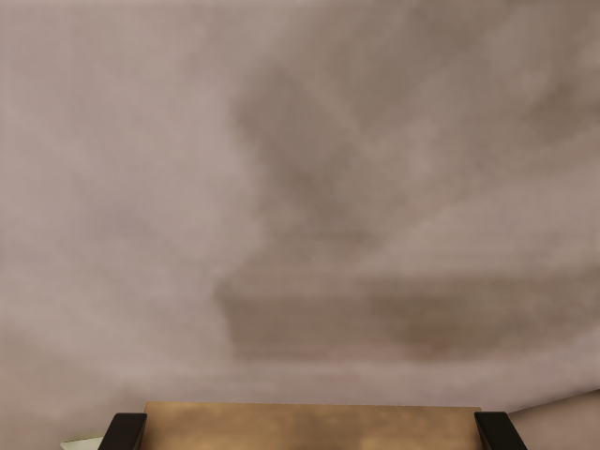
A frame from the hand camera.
Does the point at column 47, row 76 sit beyond the 40mm mark from the camera? Yes or no?
Answer:
Yes
What's the distance to the point at column 180, row 187 from the camera position in mm?
Answer:
109
what depth is the point at column 10, row 326 at
Give it in mm.
Answer:
137
Tell me the distance from the camera to the point at column 589, row 314. Give it in mm.
Answer:
133
Distance between the point at column 467, row 380 and the point at column 180, row 187 please
Give it in mm.
Answer:
97
how far is it the point at column 392, row 62 to the point at column 589, row 314
Give it in mm.
Answer:
85
Give the depth of the point at column 392, row 62 relative to the camera. Give it in mm.
Answer:
91
